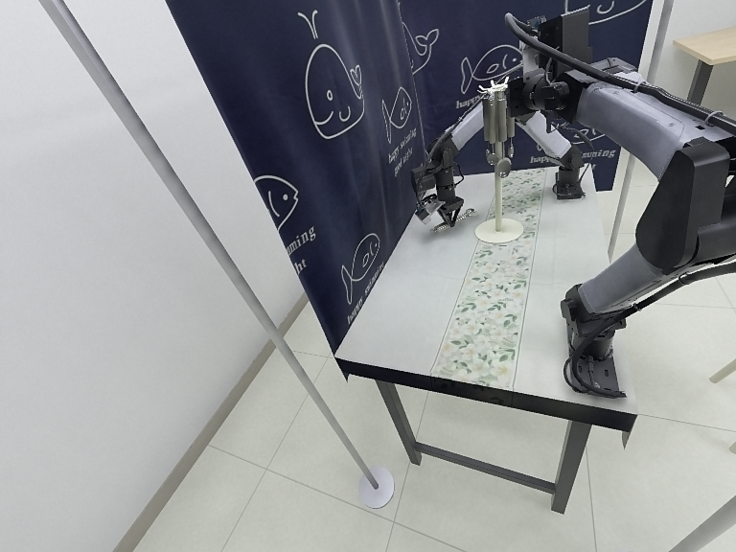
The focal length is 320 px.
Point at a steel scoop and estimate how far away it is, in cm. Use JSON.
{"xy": [502, 133], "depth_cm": 81.1}
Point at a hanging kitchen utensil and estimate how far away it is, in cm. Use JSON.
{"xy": [492, 114], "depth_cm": 79.5}
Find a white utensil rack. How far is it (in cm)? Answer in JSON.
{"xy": [496, 229], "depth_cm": 101.2}
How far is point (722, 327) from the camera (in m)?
1.336
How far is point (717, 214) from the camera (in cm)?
29.8
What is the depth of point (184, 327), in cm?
144.2
